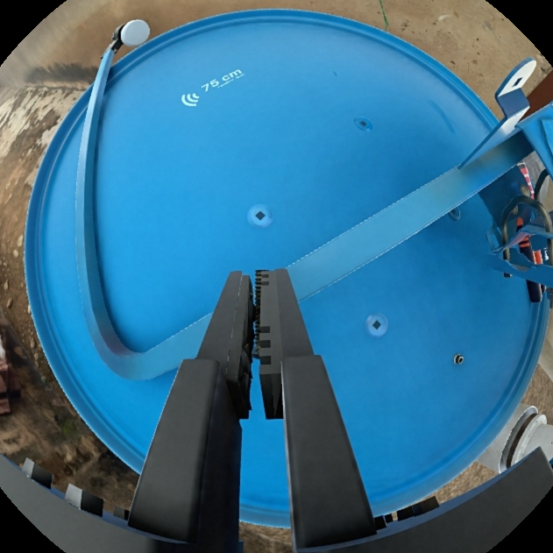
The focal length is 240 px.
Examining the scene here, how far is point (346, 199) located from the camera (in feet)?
0.574

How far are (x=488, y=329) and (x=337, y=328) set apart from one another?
17.4 centimetres

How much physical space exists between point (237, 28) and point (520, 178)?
415 millimetres

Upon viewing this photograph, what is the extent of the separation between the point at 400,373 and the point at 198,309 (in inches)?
6.59

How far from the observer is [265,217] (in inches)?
6.80

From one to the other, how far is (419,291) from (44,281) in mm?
388

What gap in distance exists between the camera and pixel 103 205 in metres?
0.178

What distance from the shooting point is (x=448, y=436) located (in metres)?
0.172

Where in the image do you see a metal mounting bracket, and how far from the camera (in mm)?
(506, 183), 113 mm

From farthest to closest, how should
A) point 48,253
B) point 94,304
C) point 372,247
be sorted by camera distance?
1. point 48,253
2. point 94,304
3. point 372,247

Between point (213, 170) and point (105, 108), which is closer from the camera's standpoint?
point (213, 170)

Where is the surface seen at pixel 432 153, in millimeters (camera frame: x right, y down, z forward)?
(157, -124, 183)

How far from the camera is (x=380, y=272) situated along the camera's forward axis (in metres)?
0.171

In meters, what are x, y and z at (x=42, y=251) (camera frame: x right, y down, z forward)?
(-0.284, -0.031, 0.190)

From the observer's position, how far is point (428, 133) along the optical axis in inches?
7.35

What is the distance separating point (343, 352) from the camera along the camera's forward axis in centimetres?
16.6

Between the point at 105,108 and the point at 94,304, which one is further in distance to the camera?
the point at 105,108

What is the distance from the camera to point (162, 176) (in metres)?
0.177
